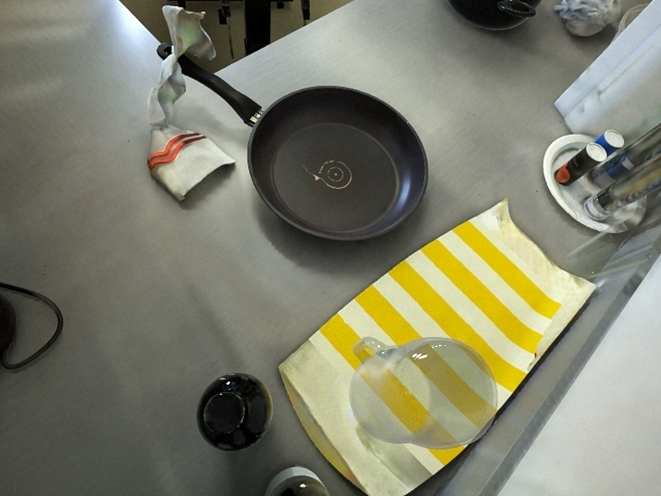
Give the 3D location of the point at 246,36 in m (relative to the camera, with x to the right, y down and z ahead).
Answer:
(-0.244, -0.619, 1.157)

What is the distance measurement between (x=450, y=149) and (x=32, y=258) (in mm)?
745

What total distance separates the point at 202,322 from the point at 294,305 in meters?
0.141

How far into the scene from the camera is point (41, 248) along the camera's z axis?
59.6 cm

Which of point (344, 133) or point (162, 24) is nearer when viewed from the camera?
point (344, 133)

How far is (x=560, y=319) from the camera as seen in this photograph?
2.140 ft

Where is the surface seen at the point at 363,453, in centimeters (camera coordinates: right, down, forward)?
(4.7, 29.2, 55.0)

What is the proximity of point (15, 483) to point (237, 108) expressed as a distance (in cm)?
60.6

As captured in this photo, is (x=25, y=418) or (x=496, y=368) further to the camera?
(x=496, y=368)

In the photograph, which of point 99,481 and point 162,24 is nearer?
point 99,481

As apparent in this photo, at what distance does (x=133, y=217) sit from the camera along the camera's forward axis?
0.636 m

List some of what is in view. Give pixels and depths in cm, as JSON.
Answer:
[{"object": "clear container", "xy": [414, 396], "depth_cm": 38.1}, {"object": "white towel", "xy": [167, 154], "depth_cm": 65.2}, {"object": "dark wine bottle", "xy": [221, 404], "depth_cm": 28.2}, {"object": "dark frying pan", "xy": [352, 173], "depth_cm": 72.7}]

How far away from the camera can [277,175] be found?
27.59 inches

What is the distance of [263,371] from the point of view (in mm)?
578

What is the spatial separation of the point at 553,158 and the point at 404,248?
40.0 cm

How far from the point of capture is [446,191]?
75.1 centimetres

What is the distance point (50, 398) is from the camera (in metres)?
0.525

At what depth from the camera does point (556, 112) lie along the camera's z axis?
2.884ft
